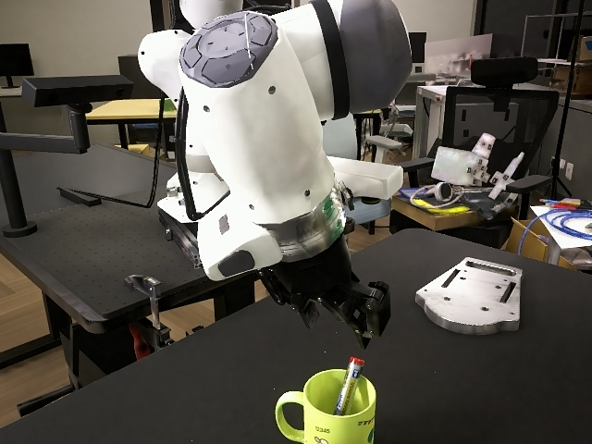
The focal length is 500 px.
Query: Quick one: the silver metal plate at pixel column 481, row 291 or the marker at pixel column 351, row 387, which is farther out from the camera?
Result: Ranking the marker at pixel column 351, row 387 and the silver metal plate at pixel column 481, row 291 by depth, the farther comes out as the silver metal plate.
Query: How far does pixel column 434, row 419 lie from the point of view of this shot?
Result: Looking through the camera, pixel column 434, row 419 is about 67.8 centimetres away.
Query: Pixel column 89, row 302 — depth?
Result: Seen from the camera, pixel column 89, row 302 lies at a depth of 85.0 centimetres.
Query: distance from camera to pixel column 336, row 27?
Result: Along the camera's viewing axis, pixel column 336, row 27 is 37.9 centimetres out.
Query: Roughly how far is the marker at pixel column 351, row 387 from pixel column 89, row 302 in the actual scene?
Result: The marker at pixel column 351, row 387 and pixel column 89, row 302 sit about 49.3 centimetres from each other.
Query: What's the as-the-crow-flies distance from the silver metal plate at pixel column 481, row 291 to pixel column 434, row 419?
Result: From the silver metal plate at pixel column 481, row 291 to pixel column 434, row 419 it is 36.3 centimetres.
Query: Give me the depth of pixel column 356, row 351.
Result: Along the camera's viewing axis, pixel column 356, row 351 is 82.4 centimetres out.
